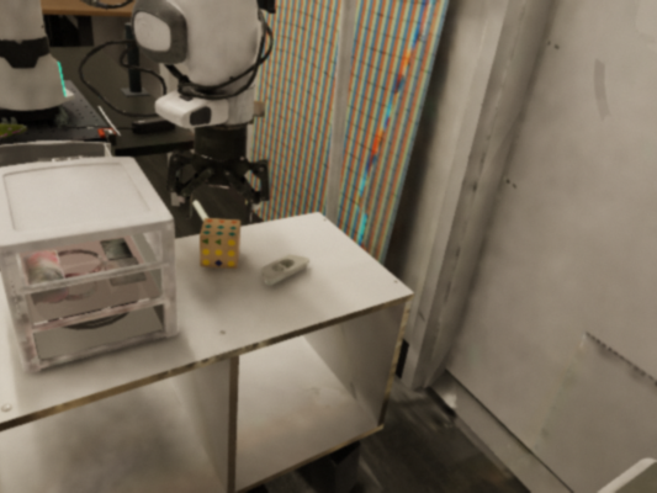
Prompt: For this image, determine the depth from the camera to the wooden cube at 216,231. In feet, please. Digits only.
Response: 2.8

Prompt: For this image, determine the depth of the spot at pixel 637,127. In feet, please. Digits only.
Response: 3.8

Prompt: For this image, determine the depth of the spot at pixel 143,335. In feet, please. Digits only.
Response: 2.3

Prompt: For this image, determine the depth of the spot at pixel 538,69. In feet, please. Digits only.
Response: 4.4

